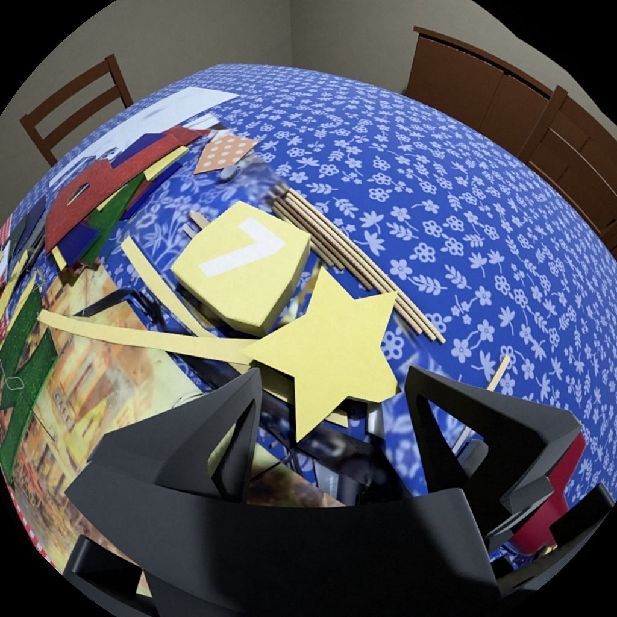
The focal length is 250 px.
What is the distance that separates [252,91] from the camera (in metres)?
0.321

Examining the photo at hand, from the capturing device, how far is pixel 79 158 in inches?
11.07

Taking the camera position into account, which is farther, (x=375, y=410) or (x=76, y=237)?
(x=76, y=237)

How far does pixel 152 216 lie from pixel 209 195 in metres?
0.062

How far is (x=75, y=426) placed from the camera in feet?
0.396

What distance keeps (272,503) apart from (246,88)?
0.572 m

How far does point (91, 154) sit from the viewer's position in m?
0.278

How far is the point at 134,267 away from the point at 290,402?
170mm

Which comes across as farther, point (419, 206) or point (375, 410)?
point (419, 206)

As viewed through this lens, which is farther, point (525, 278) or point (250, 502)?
point (525, 278)

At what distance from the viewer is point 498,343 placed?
0.153m

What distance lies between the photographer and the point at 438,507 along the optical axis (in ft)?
0.082

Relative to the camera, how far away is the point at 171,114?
11.74 inches

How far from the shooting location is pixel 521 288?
0.171 m

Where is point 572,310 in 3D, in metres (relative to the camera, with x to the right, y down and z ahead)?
(0.285, 0.002, 0.163)

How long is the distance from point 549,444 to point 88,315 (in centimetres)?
26.7

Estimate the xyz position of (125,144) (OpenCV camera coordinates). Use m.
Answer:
(-0.303, -0.271, 0.271)
